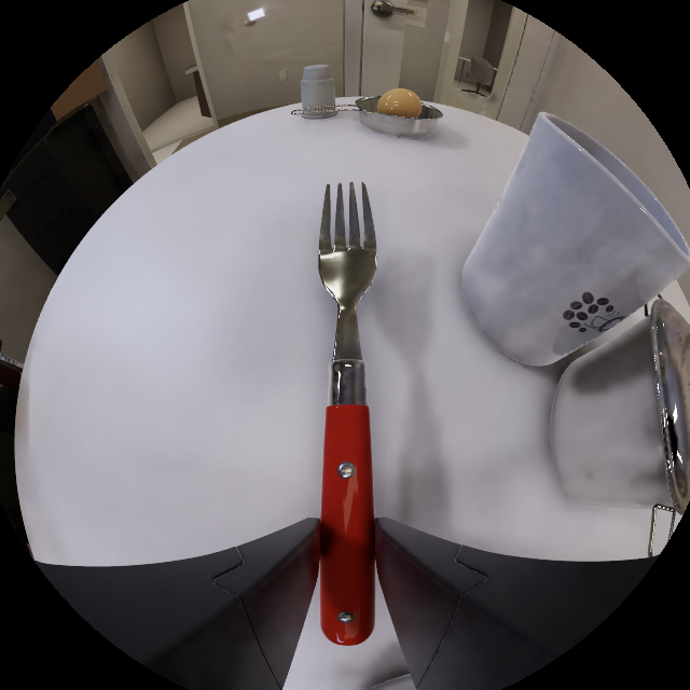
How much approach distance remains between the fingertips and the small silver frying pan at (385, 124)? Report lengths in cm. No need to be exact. 11 centimetres in the pointing direction.
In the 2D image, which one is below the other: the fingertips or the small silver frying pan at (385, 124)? The fingertips appear below the small silver frying pan at (385, 124) in the 2D image.
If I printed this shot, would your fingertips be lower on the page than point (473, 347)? Yes.
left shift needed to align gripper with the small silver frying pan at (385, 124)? No
